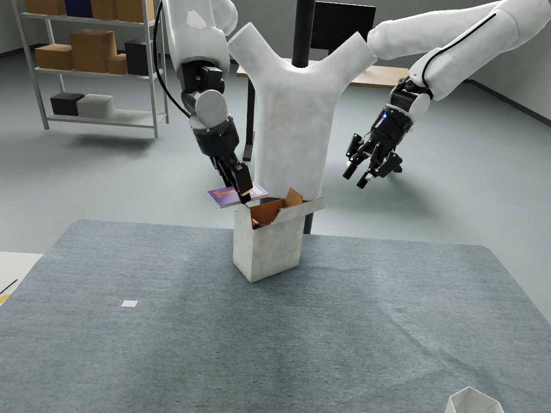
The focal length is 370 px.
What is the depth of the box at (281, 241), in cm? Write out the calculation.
Physical span ≈ 16.7 cm
Edges: (269, 202), (290, 268)
Span in pixels = √((290 − 269)² + (268 − 202)²) = 69 px
Depth = focal length × physical span ÷ span in pixels = 370 × 16.7 ÷ 69 = 89.6 cm
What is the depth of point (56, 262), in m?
0.854
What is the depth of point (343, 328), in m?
0.754
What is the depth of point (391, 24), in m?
0.947
